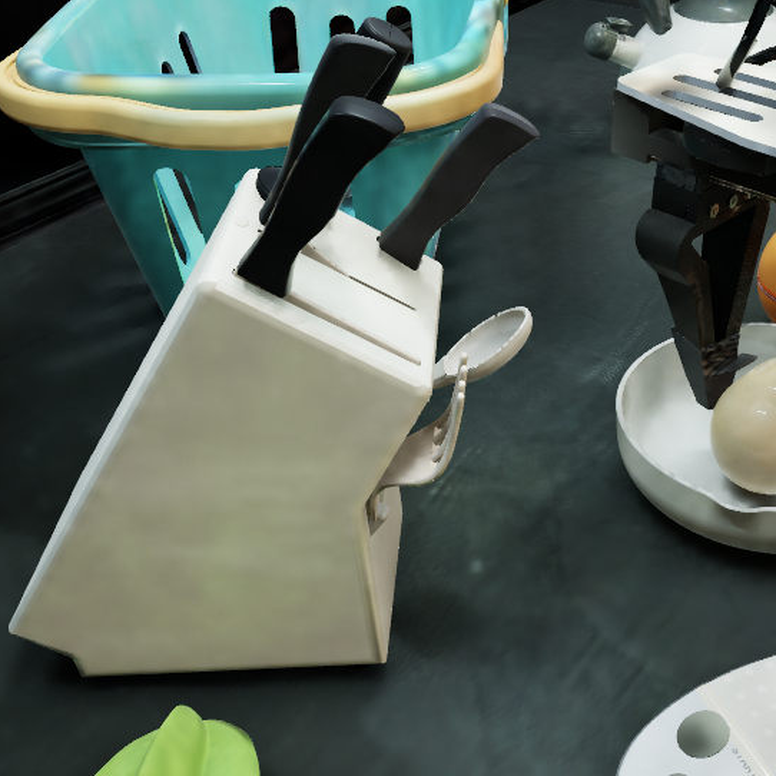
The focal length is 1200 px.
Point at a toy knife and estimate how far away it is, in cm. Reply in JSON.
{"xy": [450, 186], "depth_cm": 33.5}
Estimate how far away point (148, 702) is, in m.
0.354
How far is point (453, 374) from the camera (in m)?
0.372
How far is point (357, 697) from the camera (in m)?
0.354
